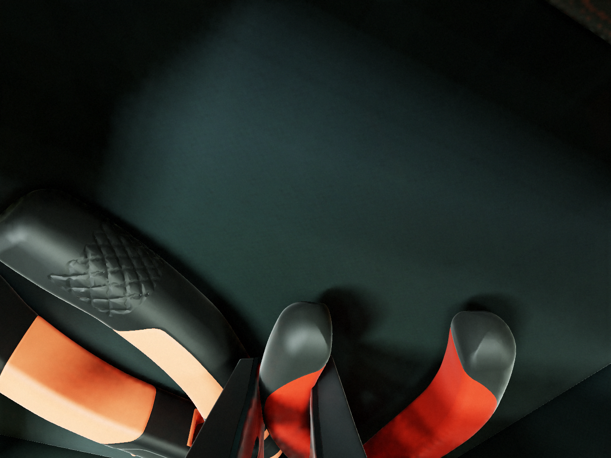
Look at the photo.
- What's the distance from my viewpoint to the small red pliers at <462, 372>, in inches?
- Relative to the camera, the small red pliers at <462, 372> sits at a depth of 3.2 inches.
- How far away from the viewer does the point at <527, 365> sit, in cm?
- The camera is separated from the point at <527, 365> by 11.4 centimeters.
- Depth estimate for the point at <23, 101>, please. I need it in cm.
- From the viewpoint of this photo, the point at <23, 101> is 7.1 centimeters away.
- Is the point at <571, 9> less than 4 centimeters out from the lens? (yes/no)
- No
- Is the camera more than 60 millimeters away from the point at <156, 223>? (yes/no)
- Yes
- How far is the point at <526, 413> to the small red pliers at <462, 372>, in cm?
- The vector from the point at <526, 413> to the small red pliers at <462, 372> has a length of 6.9 centimeters.
